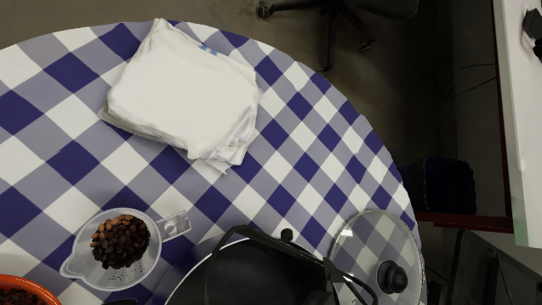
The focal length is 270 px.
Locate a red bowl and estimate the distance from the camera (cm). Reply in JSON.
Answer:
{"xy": [18, 282], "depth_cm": 27.0}

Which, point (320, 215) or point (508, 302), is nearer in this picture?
point (320, 215)

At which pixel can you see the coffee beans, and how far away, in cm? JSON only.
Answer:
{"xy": [125, 231], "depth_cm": 33.5}

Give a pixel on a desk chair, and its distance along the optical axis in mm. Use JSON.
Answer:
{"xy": [404, 13], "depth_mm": 1181}

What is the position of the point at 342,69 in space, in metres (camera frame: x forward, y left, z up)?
(1.590, -0.416, 0.484)

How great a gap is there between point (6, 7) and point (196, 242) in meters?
1.17

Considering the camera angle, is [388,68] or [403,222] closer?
[403,222]

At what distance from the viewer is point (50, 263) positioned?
0.33 m

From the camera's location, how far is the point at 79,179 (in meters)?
0.35

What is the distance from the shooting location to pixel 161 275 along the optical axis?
14.78 inches

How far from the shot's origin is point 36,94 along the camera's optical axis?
34.7 centimetres

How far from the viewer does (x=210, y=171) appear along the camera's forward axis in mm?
428

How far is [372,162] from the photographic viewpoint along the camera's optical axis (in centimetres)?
58.1

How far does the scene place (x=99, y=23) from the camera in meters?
1.07

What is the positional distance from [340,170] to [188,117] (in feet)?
1.02

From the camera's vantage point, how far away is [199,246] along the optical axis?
14.25 inches

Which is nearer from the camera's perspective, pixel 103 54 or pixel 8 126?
pixel 8 126

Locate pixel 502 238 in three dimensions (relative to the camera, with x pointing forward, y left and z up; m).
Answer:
(1.463, -1.240, -0.463)

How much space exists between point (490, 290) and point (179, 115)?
805 millimetres

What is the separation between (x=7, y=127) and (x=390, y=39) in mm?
1993

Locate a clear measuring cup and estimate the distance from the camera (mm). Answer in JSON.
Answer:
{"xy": [87, 262], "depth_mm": 297}
